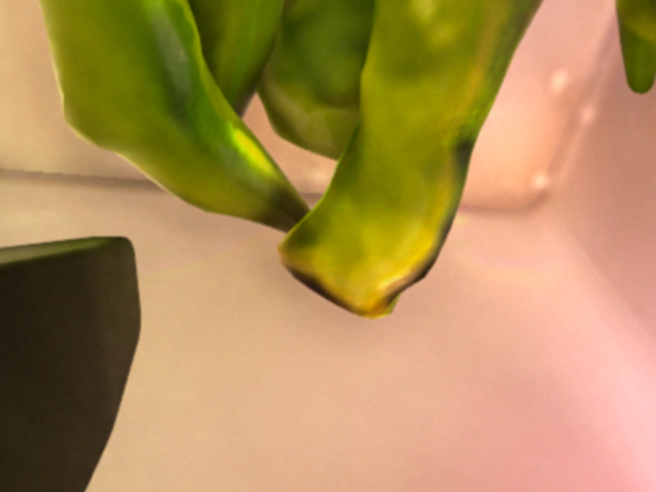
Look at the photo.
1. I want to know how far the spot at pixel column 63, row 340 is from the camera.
Roughly 6.8 centimeters
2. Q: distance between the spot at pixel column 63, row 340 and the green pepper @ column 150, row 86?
Roughly 12.4 centimeters
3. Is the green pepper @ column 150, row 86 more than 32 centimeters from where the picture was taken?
Nope
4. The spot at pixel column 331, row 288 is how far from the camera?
Roughly 21.9 centimeters
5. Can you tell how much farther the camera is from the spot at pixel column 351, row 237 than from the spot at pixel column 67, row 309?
Roughly 14.7 centimeters
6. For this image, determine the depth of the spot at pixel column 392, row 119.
Roughly 19.9 centimeters
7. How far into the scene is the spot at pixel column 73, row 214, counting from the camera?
Roughly 25.2 centimeters
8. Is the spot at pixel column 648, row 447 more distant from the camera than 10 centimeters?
Yep
